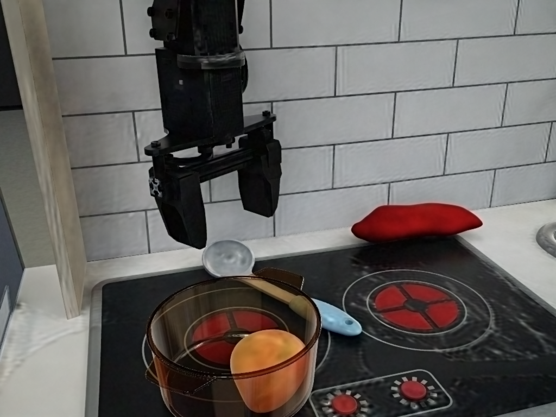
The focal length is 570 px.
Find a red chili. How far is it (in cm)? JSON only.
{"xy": [405, 220], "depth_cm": 42.4}
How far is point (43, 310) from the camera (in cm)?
36.6
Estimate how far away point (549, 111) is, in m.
0.484
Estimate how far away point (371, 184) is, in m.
0.465
